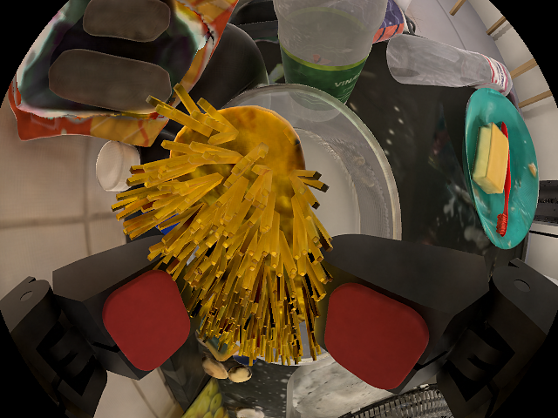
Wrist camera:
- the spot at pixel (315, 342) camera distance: 79 mm
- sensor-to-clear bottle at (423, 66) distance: 138 mm
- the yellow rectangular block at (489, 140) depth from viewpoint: 148 mm
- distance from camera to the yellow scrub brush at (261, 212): 52 mm
